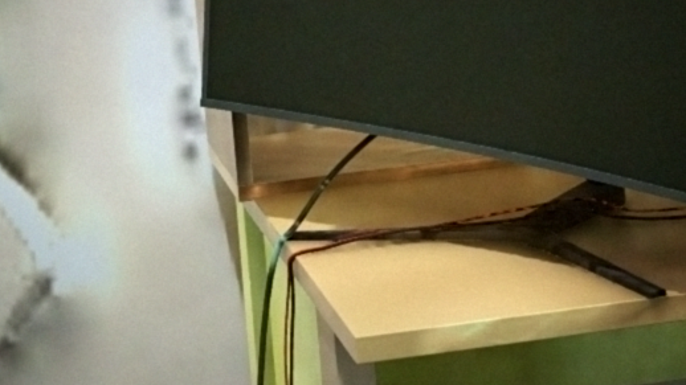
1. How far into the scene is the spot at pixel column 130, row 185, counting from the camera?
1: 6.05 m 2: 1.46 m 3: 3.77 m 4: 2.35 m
3
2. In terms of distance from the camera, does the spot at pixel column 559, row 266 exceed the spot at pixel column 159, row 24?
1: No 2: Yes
1
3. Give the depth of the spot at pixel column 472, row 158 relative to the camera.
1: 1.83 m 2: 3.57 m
2
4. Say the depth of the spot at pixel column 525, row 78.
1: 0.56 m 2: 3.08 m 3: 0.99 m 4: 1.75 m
2
